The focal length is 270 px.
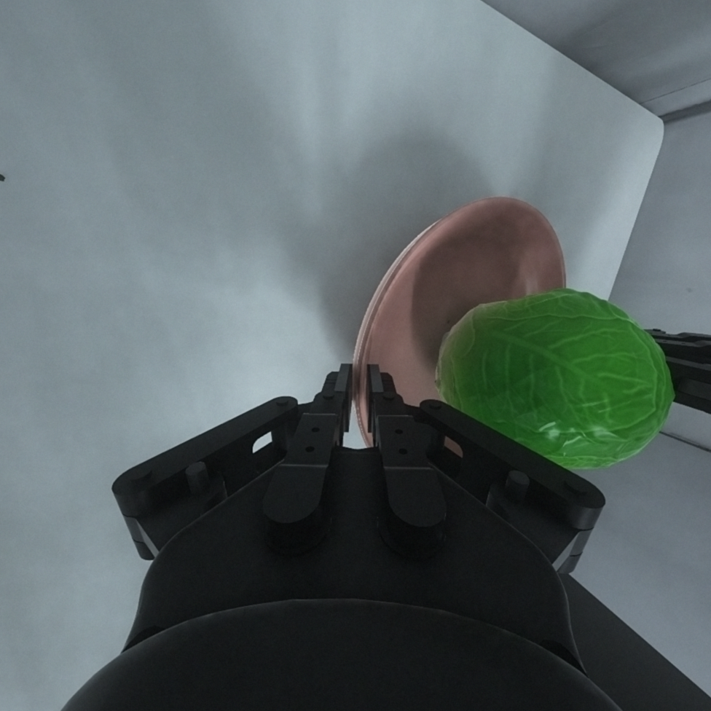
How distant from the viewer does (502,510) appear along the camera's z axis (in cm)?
7.1

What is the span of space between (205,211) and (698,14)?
15.91 inches

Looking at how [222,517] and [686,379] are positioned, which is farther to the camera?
[686,379]

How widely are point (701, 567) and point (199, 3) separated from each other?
0.808 m

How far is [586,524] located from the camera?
6.4 centimetres

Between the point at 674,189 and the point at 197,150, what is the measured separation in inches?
22.46

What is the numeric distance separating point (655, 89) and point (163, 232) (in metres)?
0.535

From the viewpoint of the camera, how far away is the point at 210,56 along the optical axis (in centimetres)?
13.6

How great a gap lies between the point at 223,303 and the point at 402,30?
8.14 inches

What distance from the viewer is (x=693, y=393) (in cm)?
15.6

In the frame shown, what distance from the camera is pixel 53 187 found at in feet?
0.410

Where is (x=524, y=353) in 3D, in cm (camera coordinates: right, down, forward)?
(7.6, -0.1, 11.9)

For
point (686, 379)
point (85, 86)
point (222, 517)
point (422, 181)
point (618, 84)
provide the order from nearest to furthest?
1. point (222, 517)
2. point (85, 86)
3. point (686, 379)
4. point (422, 181)
5. point (618, 84)

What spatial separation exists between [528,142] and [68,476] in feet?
1.437

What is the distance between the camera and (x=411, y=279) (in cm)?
16.7

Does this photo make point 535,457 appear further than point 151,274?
No

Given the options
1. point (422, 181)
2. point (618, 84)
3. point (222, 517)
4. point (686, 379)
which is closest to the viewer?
point (222, 517)

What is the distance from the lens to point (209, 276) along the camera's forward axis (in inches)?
6.45

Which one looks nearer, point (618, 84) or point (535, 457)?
point (535, 457)

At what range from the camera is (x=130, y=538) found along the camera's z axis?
189 mm

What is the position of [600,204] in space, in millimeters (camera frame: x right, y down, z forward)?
(310, -190, 337)

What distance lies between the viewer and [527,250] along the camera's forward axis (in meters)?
0.196

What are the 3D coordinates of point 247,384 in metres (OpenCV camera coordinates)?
(-0.078, 0.021, 0.195)
